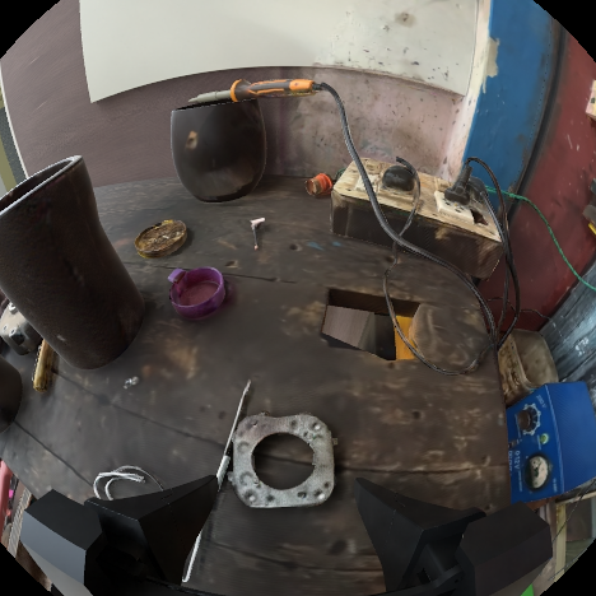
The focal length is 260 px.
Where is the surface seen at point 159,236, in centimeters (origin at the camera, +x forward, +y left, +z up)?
(31.3, 18.5, 8.3)

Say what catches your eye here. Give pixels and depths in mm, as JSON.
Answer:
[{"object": "soldering iron cord", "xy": [368, 184], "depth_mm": 233}, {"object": "dark round container", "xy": [219, 156], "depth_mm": 312}, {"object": "grey metal plate", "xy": [242, 452], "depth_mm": 141}, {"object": "purple plastic cap", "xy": [195, 302], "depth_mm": 239}, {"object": "dark hollow cylinder", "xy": [33, 262], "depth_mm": 106}]

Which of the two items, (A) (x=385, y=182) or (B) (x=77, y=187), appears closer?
(B) (x=77, y=187)

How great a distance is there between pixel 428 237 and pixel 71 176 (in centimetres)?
33.9

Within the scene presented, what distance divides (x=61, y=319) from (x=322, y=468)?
8.25 inches

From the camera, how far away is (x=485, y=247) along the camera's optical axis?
245mm

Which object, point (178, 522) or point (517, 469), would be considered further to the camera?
point (517, 469)

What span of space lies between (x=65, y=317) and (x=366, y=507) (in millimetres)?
229

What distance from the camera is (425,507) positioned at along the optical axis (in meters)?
0.070

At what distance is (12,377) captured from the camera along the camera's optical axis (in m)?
0.142

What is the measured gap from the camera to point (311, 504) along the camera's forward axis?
0.119 metres

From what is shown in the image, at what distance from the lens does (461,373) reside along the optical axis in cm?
18.8

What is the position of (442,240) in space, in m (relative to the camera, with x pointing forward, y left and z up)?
(0.268, -0.167, 0.067)

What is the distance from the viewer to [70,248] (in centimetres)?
12.8

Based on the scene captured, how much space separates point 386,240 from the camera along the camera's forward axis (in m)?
0.303

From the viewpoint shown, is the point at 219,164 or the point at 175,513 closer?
the point at 175,513

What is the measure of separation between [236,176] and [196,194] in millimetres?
73

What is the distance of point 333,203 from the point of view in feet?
0.967
